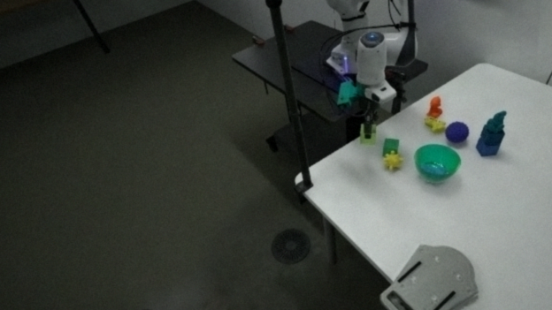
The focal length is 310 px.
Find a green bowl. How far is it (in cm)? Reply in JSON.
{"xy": [438, 156], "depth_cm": 116.9}
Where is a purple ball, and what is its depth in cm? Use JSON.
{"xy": [459, 134], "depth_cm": 119.4}
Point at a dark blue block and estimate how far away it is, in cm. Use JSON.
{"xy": [488, 134], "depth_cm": 111.5}
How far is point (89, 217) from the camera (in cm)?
209.1
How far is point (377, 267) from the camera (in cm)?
95.7
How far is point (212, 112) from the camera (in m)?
2.743
